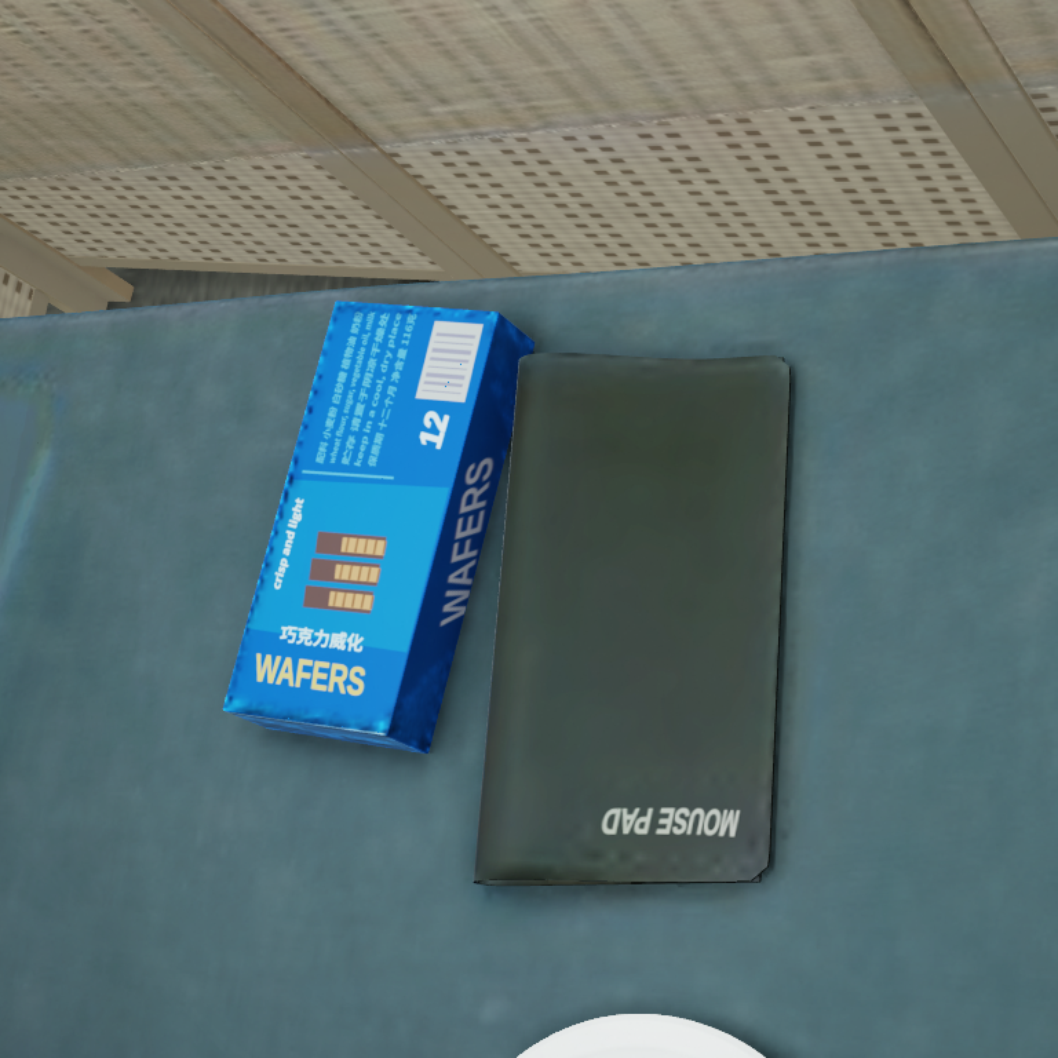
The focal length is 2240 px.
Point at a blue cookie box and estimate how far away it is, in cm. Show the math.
Pixel: (393, 543)
Opposite edges: (323, 738), (435, 307)
Apparent size = sqrt((435 - 323)^2 + (738 - 307)^2) = 445 px
Real size: about 21.7 cm
Distance from the camera = focal length * real size / apparent size = 2240 * 21.7 / 445 = 109.2 cm
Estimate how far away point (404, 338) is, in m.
1.096
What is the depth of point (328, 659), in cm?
105.9
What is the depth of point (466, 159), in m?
1.712
